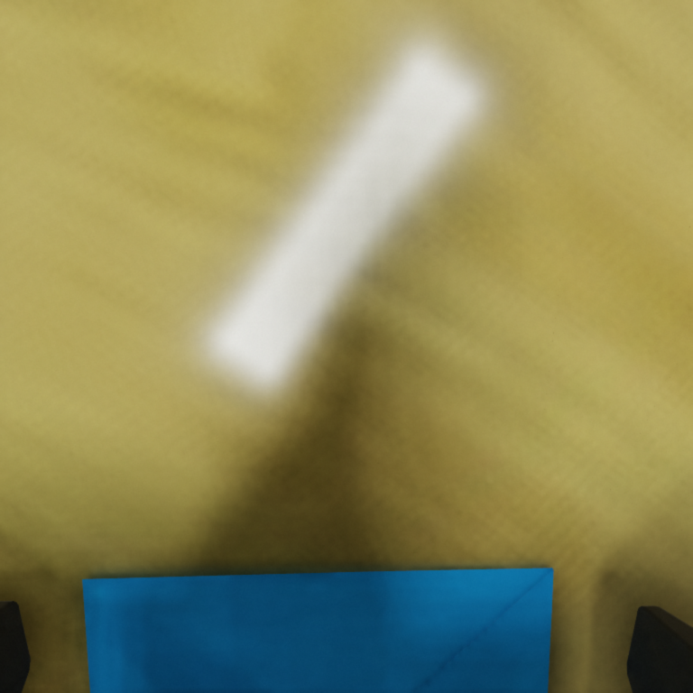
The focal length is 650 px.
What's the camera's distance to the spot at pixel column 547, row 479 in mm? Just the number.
116
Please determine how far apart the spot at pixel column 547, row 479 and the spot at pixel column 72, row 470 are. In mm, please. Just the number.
85
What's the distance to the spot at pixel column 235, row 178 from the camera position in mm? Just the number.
108
